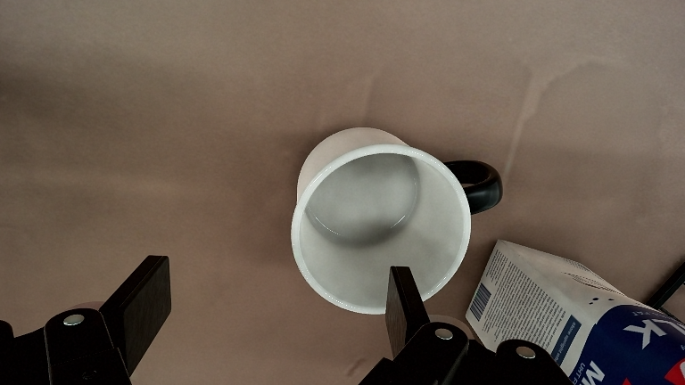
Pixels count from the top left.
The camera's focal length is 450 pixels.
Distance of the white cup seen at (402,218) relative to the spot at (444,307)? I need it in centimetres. 8.8 centimetres
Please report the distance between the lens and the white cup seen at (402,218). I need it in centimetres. 32.3 centimetres
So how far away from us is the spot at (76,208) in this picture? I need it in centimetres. 30.4 centimetres
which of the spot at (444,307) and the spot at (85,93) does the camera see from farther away the spot at (444,307)
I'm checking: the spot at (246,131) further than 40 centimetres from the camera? no
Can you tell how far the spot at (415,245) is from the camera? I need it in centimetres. 29.1 centimetres
